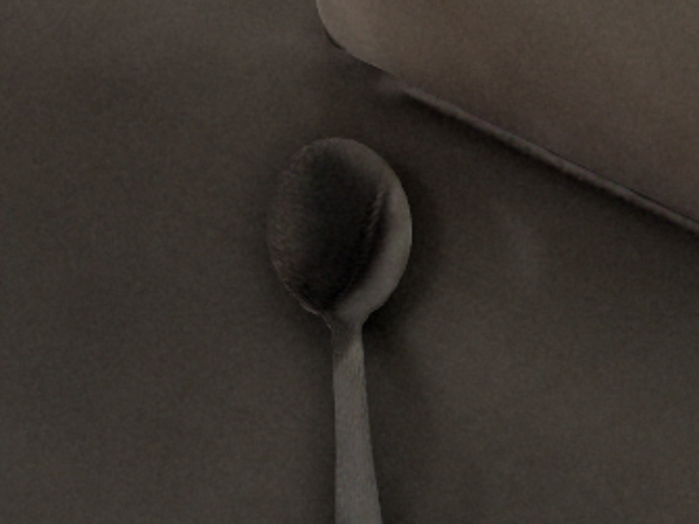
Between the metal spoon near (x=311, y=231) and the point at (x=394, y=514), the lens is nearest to the point at (x=394, y=514).
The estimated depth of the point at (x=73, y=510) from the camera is 223 mm.
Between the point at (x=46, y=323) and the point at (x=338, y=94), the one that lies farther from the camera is the point at (x=338, y=94).
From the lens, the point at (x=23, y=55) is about 308 mm away.
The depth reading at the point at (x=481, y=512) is 217 mm.
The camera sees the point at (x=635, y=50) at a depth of 224 mm.
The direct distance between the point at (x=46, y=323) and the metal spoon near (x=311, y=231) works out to 68 mm.
